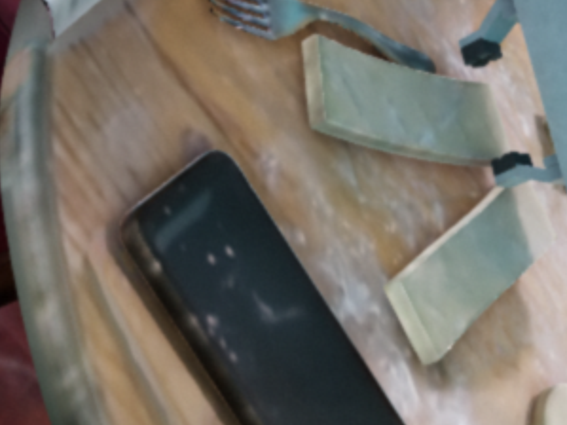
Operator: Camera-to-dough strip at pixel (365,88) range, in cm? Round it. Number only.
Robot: 59
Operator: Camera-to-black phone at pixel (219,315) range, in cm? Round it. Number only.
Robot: 47
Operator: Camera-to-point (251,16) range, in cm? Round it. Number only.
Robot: 56
